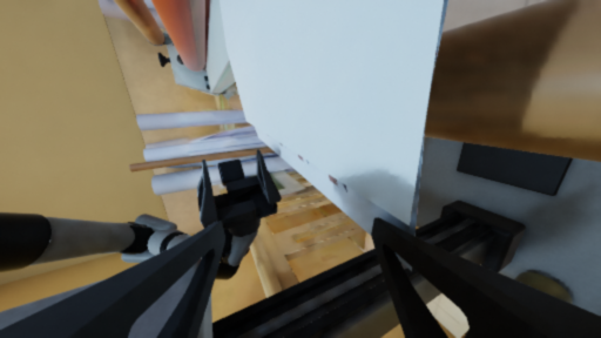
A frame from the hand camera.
Query: what depth is the spot at pixel (258, 45) at
Roughly is fine.
Result: 0.17 meters.
Query: From the fingertips, how would one move along the gripper's axes to arrive at the spot at pixel (497, 48)? Roughly is fine.
Result: 0.11 meters to the right, then 0.10 meters up, then 0.04 meters forward.
Query: Looking at the wrist feed, should the fingers be moved up or down to point at the spot at pixel (258, 45)?
Result: Up.
Query: how far ahead along the gripper direction is the spot at pixel (504, 25)
Roughly is fine.
Result: 0.04 meters.
